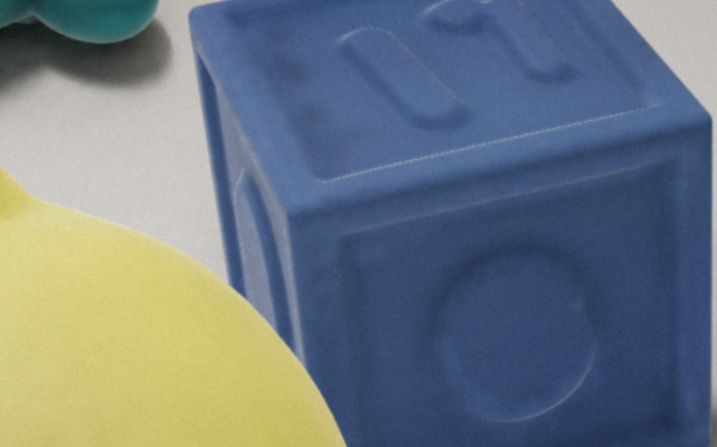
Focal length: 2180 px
1. Any idea how far point [584, 434] is from the blue block at [506, 265] (millimetres)?
roughly 33 mm
2. I want to know how far point [610, 427] is from the camera. (in millimetres)
289 mm from the camera.
3. How far is the blue block at [506, 265] from where the picture was taken (millimetres)?
Roughly 268 mm.
4. Which one is closer up, point [179, 58] or point [584, 434]?
Point [584, 434], I think.
5. is point [676, 211] nearer to camera compared to point [103, 388]
(Y/N)
N
6. How far from the camera would you say point [371, 227] is (millimetres)?
260 mm or so.
7. How far back from the lens is point [513, 260] (millimetres)?
It's roughly 268 mm from the lens.
